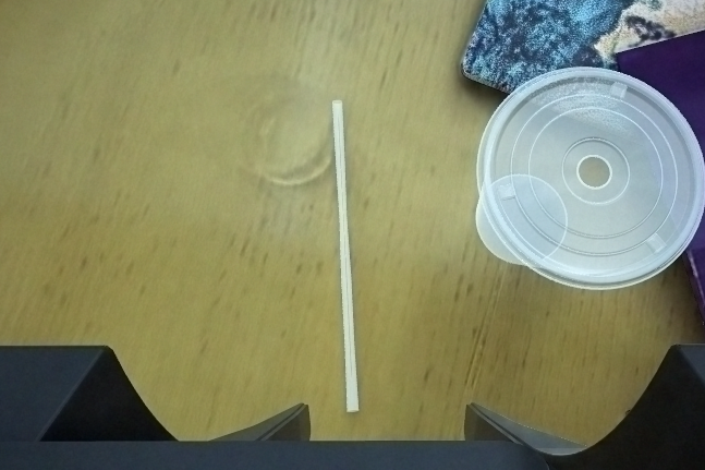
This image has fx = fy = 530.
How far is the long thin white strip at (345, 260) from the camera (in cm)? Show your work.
Actual span ≈ 19.7 cm
Edge pixels: (338, 100), (352, 412)
Span in the image = √((352 - 338)² + (412 - 100)²) = 312 px
Distance from the camera = focal length × actual span / span in the image = 530 × 19.7 / 312 = 33.5 cm
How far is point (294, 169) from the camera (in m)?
0.353
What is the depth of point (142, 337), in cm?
33.3
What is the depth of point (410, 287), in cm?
33.9
